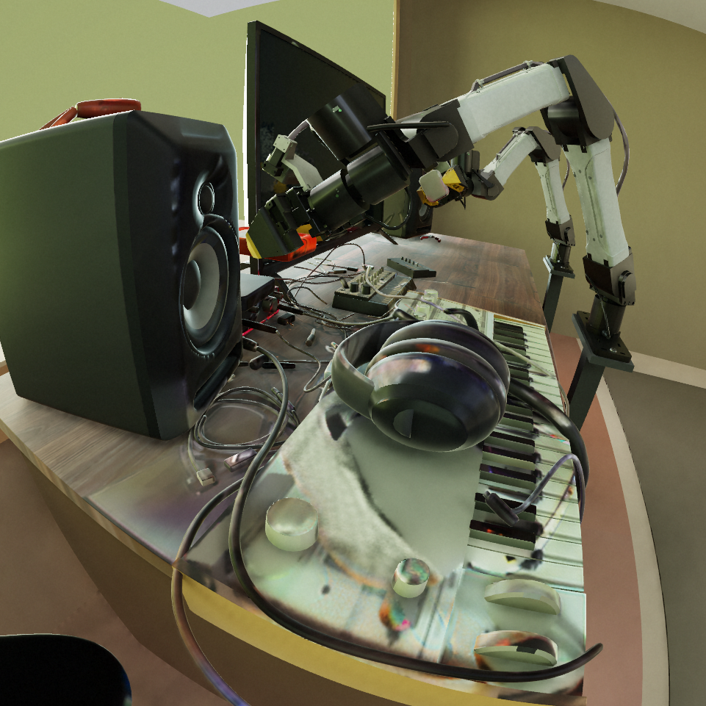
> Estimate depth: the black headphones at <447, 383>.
around 23.9 centimeters
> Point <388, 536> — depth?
around 20.8 centimeters
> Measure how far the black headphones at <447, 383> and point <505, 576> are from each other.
around 12.3 centimeters
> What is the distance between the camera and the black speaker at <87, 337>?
around 27.3 centimeters
